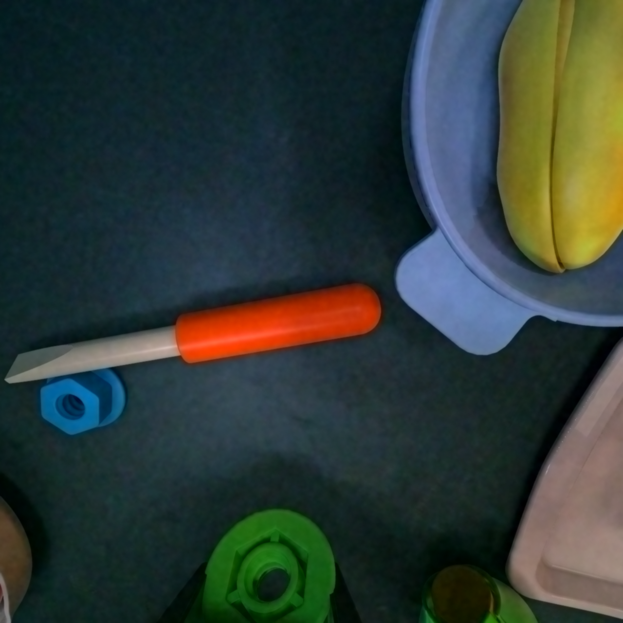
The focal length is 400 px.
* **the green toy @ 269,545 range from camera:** 0.109m
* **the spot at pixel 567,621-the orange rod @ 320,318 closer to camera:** the orange rod @ 320,318
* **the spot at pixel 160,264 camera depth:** 0.162m
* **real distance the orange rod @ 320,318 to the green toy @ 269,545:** 0.073m
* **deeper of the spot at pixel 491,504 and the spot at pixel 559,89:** the spot at pixel 491,504
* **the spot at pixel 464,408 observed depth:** 0.178m
